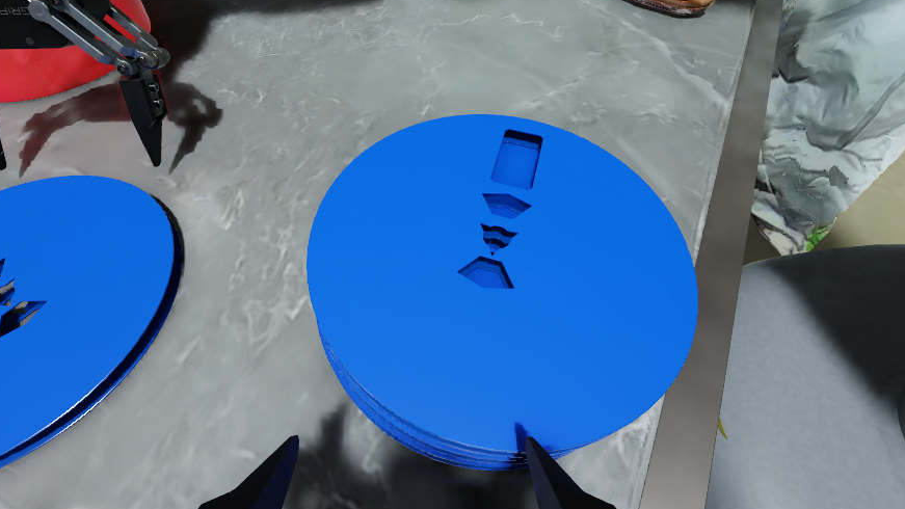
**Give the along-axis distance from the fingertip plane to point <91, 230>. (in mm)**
around 131mm

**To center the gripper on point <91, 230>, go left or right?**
left

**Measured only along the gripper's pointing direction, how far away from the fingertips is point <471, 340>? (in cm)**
around 3.7cm

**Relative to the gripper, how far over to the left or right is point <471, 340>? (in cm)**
right by 2.3cm

